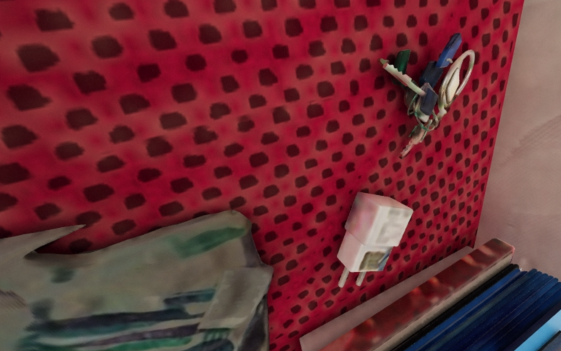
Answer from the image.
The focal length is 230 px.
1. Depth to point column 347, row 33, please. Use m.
Estimated at 0.118 m.
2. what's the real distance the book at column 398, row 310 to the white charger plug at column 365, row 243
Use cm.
I'd say 8.3 cm.
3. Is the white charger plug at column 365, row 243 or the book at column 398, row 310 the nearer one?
The white charger plug is the nearer one.
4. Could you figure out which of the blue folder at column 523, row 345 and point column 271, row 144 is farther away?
That would be the blue folder at column 523, row 345.
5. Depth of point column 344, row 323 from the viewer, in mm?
That's 186 mm.
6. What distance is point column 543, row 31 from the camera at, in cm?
That's 18.5 cm.
